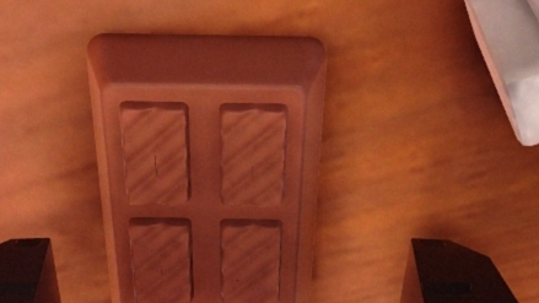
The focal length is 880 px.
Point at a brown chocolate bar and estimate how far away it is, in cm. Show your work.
Location: (240, 158)
Endpoints: (101, 204), (316, 204)
Apparent size = 316 − 101 = 215 px
True size ≈ 3.3 cm
Depth = focal length × true size ÷ apparent size = 880 × 3.3 ÷ 215 = 13.5 cm
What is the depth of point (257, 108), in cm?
12.0
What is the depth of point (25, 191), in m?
0.14
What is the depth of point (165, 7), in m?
0.12
